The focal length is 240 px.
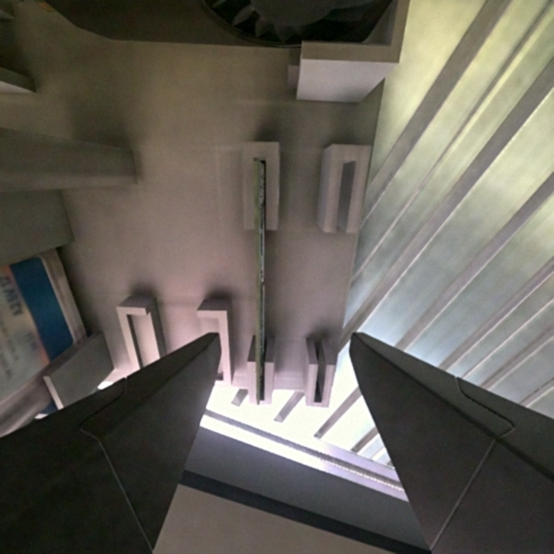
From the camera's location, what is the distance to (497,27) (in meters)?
0.102

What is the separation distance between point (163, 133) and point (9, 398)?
14.7cm

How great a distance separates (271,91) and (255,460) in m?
1.960

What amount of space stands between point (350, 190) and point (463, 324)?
0.131 meters

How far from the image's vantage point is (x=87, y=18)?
69mm

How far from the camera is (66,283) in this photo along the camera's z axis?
141 mm

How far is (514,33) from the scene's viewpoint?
0.103 meters

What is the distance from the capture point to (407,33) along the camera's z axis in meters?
0.104

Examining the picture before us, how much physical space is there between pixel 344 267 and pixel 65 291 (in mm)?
166

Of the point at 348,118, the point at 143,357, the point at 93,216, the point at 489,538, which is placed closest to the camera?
the point at 489,538

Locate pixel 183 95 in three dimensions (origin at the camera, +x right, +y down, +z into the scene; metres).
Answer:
(-0.043, -0.083, 0.109)

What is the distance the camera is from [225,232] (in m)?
0.133

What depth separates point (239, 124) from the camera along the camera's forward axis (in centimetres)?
11.2

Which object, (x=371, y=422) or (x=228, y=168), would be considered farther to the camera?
(x=371, y=422)

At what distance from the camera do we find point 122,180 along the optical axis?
112mm

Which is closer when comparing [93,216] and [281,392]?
[93,216]

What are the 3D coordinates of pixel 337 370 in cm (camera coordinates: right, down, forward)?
(4.6, 7.1, 17.9)
